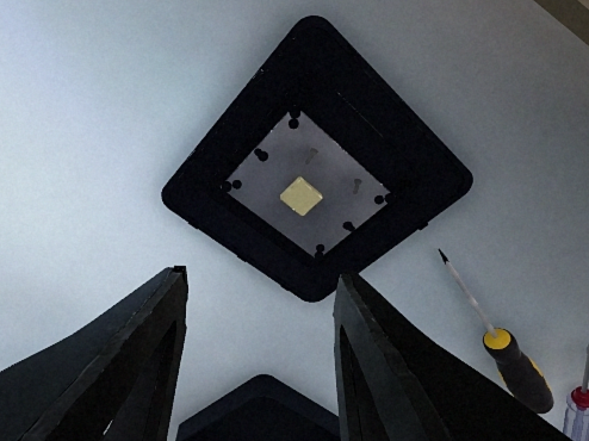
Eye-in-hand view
**Question:** Give me the side offset to the black square electronics at (332, 85), measured from the fingertips.
**Answer:** Right by 1.0 inches.

**Question:** Left of the end effector or right of it, where's the yellow black screwdriver at (537, 389)?
**Answer:** Right.

**Question:** depth of the yellow black screwdriver at (537, 389)
**Answer:** Roughly 9.0 inches.

